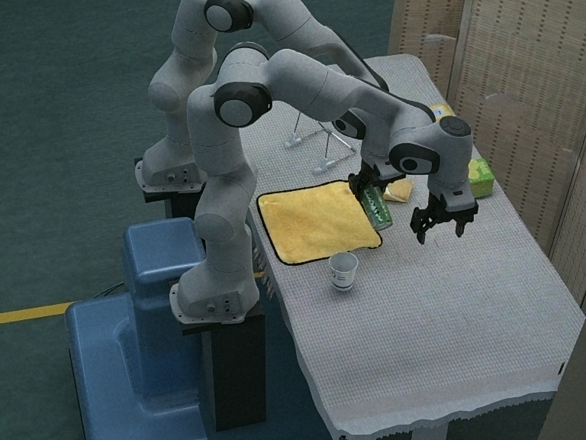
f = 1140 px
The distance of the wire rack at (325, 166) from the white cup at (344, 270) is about 0.42 m.
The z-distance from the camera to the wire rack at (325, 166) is 3.23 m.
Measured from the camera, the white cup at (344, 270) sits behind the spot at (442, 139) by 0.51 m.
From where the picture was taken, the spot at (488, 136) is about 3.70 m away.
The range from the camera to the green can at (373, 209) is 2.96 m.
